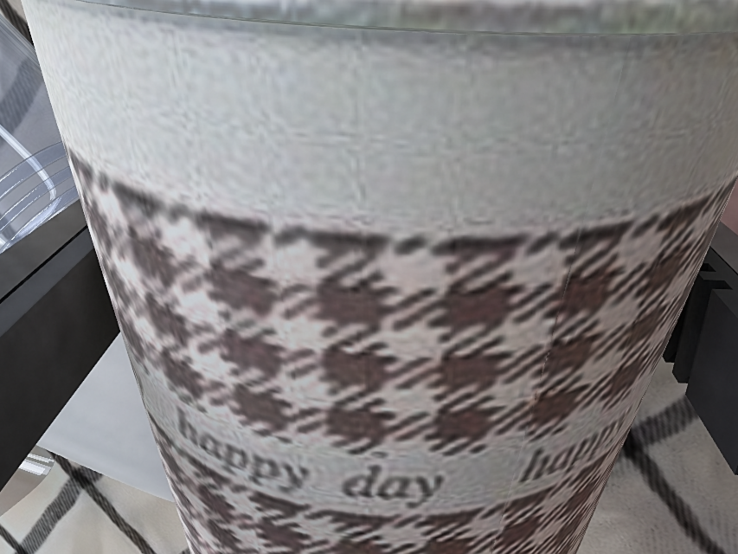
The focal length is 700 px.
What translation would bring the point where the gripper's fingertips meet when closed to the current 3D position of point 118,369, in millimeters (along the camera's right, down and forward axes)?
(-62, 30, 62)

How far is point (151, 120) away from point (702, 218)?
41mm

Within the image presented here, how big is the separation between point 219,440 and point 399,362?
0.067 feet

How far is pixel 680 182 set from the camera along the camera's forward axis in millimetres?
48

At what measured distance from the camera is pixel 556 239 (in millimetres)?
45

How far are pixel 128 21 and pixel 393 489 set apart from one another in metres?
0.040

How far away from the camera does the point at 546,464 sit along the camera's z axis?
0.060 metres

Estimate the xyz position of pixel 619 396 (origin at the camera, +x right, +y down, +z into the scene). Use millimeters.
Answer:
(22, 11, 61)

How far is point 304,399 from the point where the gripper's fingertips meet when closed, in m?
0.050

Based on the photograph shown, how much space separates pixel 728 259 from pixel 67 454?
159mm

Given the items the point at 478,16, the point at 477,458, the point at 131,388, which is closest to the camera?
the point at 478,16

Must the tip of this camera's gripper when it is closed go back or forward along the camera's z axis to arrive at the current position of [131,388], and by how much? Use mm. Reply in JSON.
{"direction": "forward", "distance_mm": 62}

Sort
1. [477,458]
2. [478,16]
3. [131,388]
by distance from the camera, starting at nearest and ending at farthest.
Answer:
[478,16] < [477,458] < [131,388]

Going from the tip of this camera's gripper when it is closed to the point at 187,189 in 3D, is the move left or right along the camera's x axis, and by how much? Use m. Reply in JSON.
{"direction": "left", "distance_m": 0.016}

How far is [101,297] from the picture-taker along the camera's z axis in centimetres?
7.4

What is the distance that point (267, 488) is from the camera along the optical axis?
6.1cm

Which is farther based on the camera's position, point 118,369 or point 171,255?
point 118,369

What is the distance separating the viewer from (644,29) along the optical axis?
36 millimetres

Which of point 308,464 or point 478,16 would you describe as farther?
point 308,464

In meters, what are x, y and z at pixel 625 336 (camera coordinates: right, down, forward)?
(0.021, 0.005, 0.055)

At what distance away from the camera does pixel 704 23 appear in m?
0.037

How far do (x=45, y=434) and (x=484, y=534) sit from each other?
14.0 centimetres

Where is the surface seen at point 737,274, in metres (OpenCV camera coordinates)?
(0.036, 0.000, 0.068)

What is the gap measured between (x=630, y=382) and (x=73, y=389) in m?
0.052

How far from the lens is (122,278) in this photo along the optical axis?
58 mm

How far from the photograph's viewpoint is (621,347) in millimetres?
56
